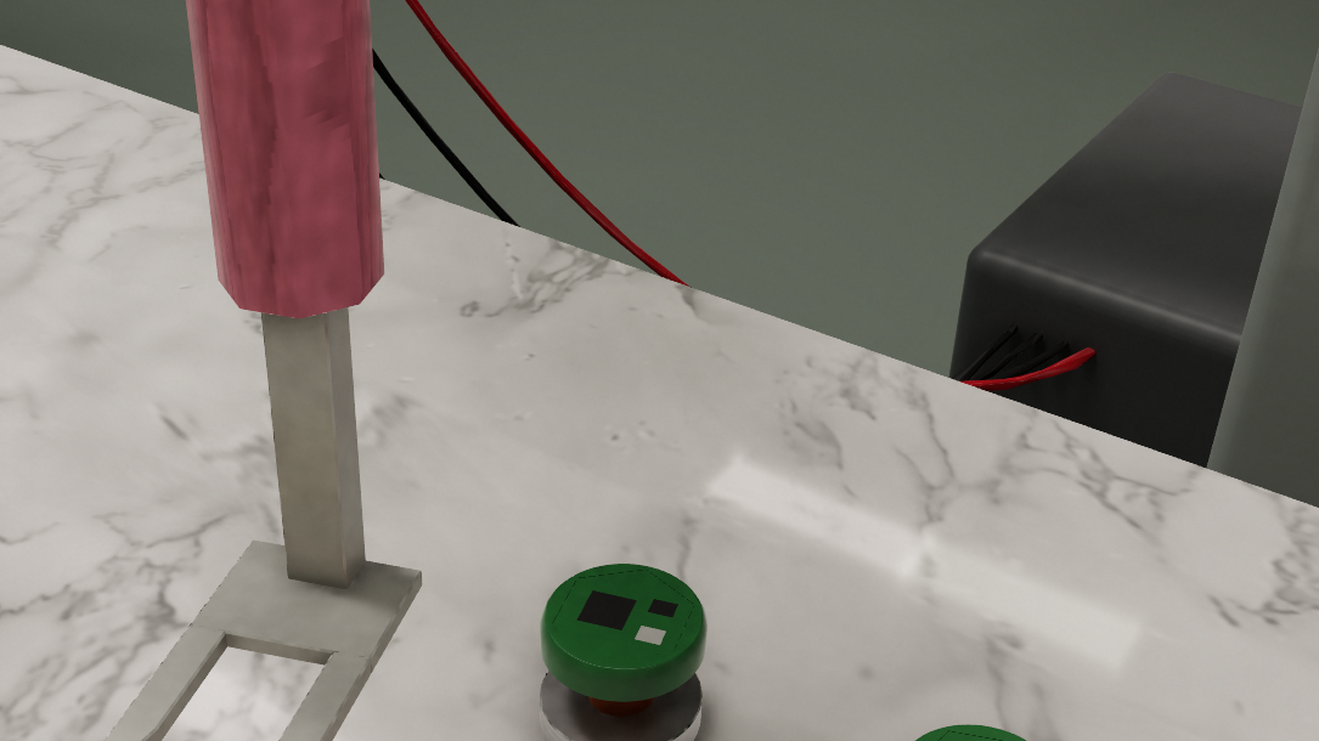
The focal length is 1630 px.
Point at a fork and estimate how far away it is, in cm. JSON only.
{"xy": [296, 173], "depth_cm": 19.1}
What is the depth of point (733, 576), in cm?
36.7
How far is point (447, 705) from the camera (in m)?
0.327
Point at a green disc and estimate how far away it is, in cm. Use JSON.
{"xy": [641, 621], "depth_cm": 31.1}
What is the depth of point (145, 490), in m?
0.377
